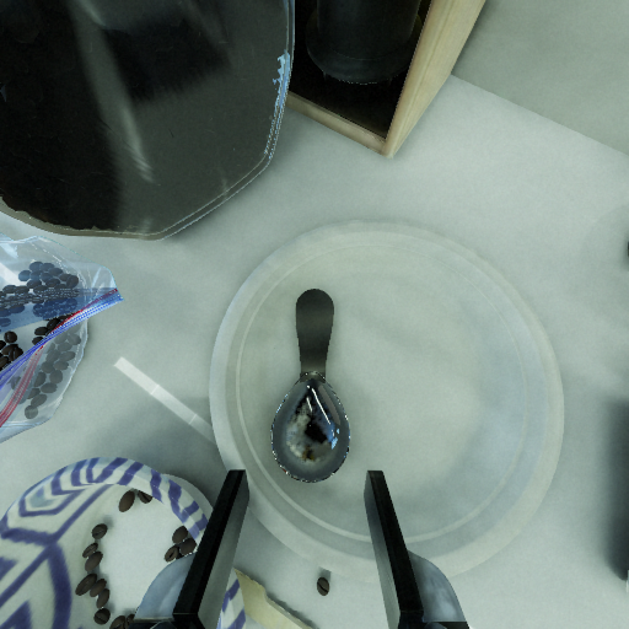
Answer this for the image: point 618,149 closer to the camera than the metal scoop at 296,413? no
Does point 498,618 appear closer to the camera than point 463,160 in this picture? yes
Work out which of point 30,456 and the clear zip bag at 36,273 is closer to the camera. The clear zip bag at 36,273 is in front.
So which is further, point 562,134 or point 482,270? Looks like point 562,134.
